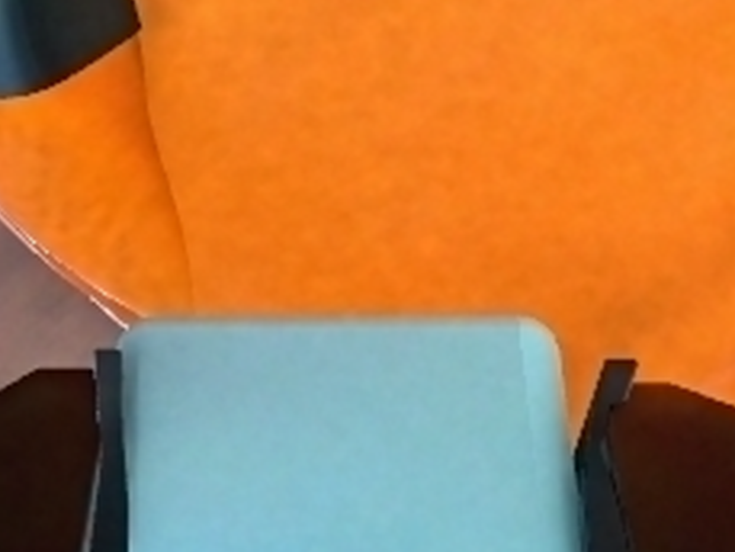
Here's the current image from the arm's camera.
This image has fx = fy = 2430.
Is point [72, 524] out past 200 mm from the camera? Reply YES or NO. NO
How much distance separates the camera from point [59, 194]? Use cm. Roughly 21.5 cm.
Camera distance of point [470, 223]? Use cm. Estimated at 23.0 cm.
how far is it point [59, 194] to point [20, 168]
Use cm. Approximately 0.5 cm.
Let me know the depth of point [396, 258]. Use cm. It's about 23.2 cm away.
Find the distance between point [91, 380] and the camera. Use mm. 130 mm, roughly.
